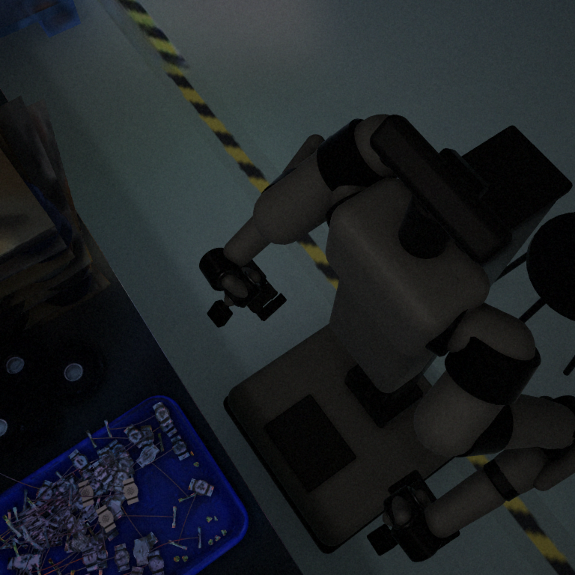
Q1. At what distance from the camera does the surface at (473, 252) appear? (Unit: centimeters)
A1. 64.0

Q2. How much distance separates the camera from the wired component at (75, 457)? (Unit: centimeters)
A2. 110.3

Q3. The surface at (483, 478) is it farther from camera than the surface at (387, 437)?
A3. No

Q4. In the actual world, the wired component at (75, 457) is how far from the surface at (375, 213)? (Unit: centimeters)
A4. 66.1

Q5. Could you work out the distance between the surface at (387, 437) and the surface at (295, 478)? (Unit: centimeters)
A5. 25.6

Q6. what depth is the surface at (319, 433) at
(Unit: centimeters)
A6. 169.4

